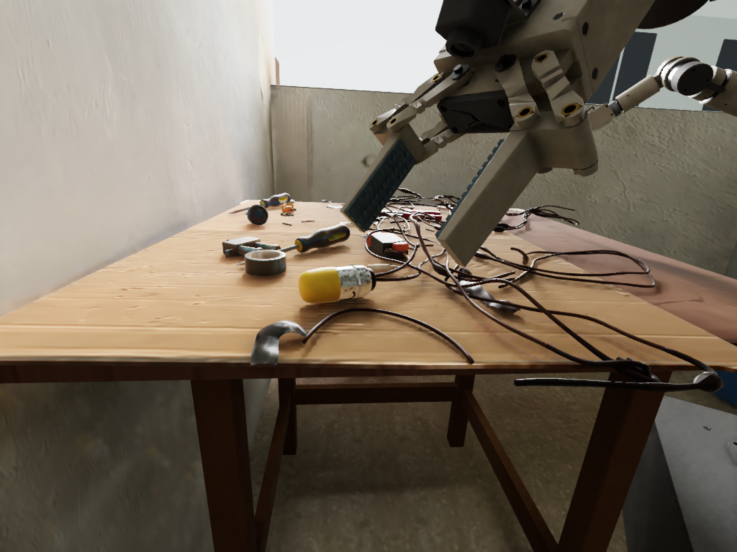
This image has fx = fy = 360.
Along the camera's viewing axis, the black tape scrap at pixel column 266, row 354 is 21.8 cm out.
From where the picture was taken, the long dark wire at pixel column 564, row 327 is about 23.9 cm away.
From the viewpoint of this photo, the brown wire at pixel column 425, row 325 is 26.4 cm away.
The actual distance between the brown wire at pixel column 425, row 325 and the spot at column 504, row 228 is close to 43.8 cm.
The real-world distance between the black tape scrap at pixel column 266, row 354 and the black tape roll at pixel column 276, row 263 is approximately 15.7 cm.
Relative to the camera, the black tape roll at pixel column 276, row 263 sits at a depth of 36.0 cm.
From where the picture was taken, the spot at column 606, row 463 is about 44.6 cm away.
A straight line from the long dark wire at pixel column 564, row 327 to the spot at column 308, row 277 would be 18.7 cm long.
